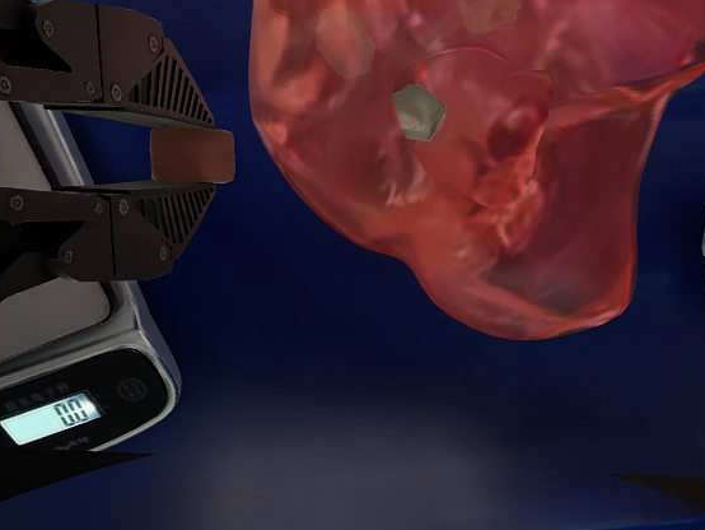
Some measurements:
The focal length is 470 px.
Input: From where this photo was taken, how far away is the surface at (1, 384)? Use cm.
Output: It's 25.4 centimeters away.
Input: Please report the distance between the lens and the surface at (92, 110). Use cm.
Output: That's 13.5 centimeters.
Input: Estimate the distance from the camera to the surface at (195, 168). Use cm.
Output: Close to 18.9 centimeters.
Input: distance from camera to the surface at (24, 254)? Use cm.
Output: The surface at (24, 254) sits about 10.4 centimeters away.
Input: What is the depth value of the surface at (26, 111)? Use cm.
Output: Around 23.5 centimeters.
Input: Looking at this photo, what's the depth of the surface at (97, 409)? Use cm.
Output: 26.4 centimeters from the camera.
